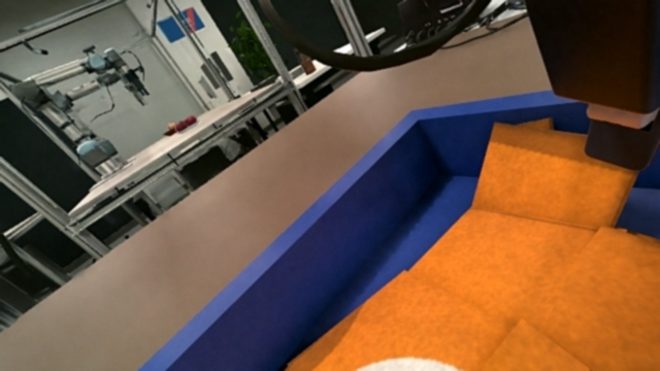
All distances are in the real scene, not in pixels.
Pixel (262, 307) lies at a distance from pixel (554, 109) of about 224 mm.
In this photo, of pixel (493, 23) and pixel (368, 291), the more distant one is pixel (493, 23).
The distance from the camera to pixel (567, 304) is 124 mm.
In terms of distance to the camera, between pixel (554, 109) and pixel (642, 362) the larger belongs to pixel (554, 109).
The distance from the camera to pixel (461, 99) is 417 mm.
The straight-line distance between pixel (461, 99) and pixel (567, 304) is 354 mm.
Pixel (262, 307) has a depth from the camera of 184 mm.
In the real scene, pixel (642, 362) and pixel (493, 23) are separated by 775 mm, point to point.
